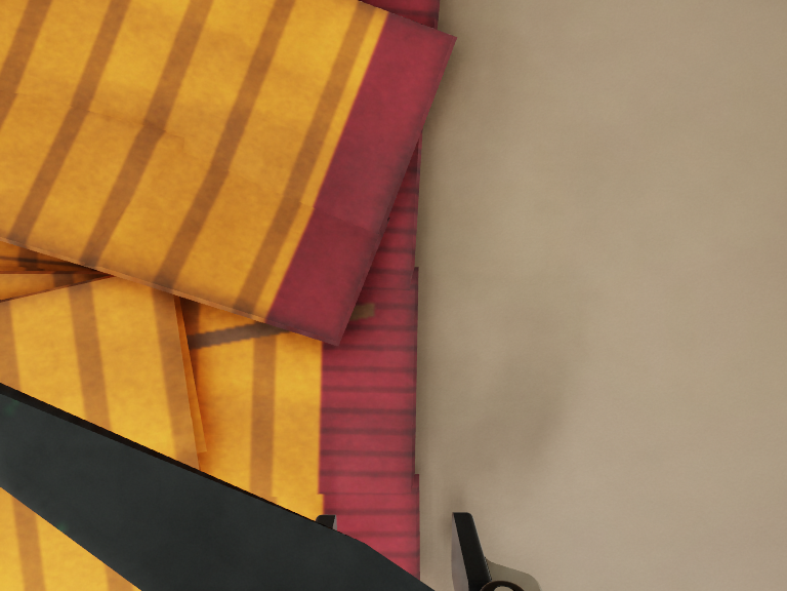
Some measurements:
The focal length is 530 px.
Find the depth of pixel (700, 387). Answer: 182 mm
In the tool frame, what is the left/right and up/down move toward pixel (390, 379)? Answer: left: 1 mm and up: 49 mm
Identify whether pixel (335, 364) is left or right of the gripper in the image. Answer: left
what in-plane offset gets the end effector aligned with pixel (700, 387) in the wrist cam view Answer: right: 106 mm and up: 45 mm
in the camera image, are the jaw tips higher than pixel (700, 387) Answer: no
